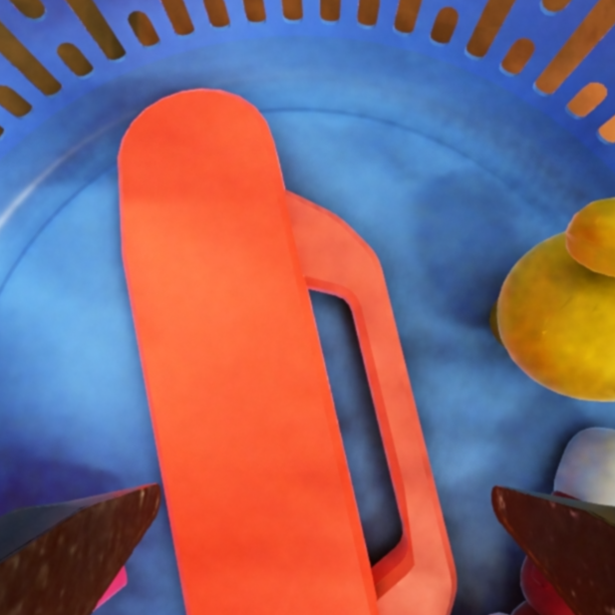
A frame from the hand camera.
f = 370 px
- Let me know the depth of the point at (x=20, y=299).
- 18.3 cm.
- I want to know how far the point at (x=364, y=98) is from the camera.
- 18.6 cm.
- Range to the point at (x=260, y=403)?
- 14.9 cm.
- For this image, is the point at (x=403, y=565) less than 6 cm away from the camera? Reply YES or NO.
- NO.
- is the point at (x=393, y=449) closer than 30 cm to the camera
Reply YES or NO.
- YES.
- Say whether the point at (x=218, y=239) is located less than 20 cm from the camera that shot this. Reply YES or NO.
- YES.
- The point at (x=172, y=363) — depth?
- 15.2 cm.
